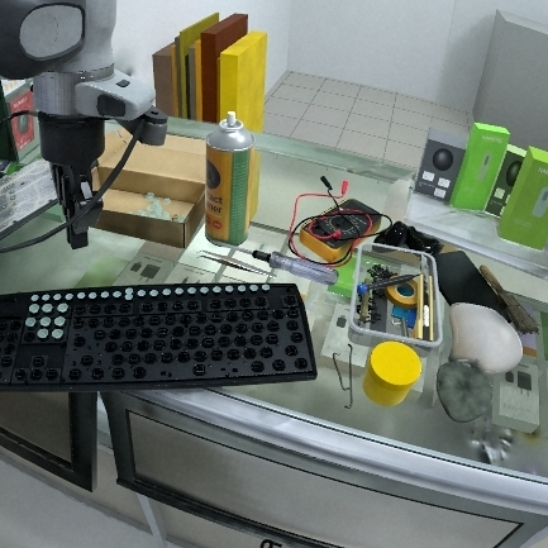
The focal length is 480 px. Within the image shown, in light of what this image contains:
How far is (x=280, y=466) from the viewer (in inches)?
20.21

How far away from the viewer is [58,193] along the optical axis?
53.3cm

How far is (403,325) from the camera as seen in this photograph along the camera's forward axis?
1.939ft

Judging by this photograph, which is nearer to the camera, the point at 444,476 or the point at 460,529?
the point at 444,476

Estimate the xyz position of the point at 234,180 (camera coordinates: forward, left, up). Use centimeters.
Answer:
(61.1, 4.9, 12.0)

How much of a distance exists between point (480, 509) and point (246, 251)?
44.6 cm

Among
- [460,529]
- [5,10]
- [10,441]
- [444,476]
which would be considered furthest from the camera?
[10,441]

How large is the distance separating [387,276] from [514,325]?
0.192 m

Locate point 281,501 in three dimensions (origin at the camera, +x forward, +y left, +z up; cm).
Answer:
(55.5, -1.6, -28.2)

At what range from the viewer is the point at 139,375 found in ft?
1.650

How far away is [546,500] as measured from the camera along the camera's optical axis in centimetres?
43.6

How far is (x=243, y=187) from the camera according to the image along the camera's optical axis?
0.627 metres

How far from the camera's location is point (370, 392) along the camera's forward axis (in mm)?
515

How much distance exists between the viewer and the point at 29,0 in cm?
30.5

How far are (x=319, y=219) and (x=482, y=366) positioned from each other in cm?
30.0

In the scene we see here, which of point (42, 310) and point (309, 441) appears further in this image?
point (42, 310)

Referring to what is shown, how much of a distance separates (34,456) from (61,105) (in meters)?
0.505

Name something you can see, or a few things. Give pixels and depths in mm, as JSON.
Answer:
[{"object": "display counter", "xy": [155, 463], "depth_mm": 589}, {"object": "spray can", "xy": [230, 186], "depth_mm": 616}]
